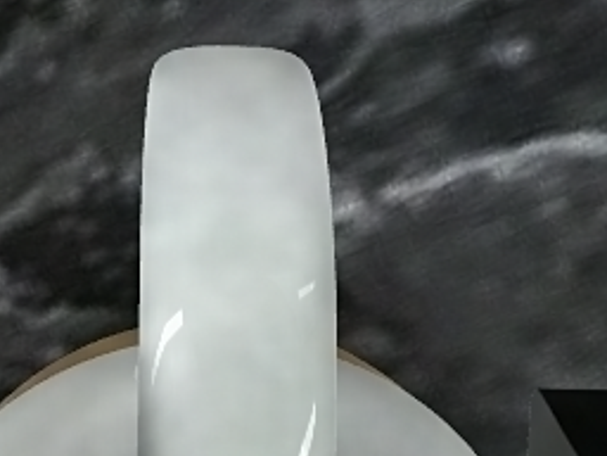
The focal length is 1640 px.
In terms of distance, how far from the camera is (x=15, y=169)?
0.747 feet

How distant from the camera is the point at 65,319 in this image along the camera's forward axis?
234 mm

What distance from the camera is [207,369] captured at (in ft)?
0.422

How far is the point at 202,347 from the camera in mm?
129

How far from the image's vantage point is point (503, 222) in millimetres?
236

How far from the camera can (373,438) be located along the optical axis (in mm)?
181

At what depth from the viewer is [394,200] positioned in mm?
234

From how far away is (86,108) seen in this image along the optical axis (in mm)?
226

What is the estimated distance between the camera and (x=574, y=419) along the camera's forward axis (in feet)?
0.386
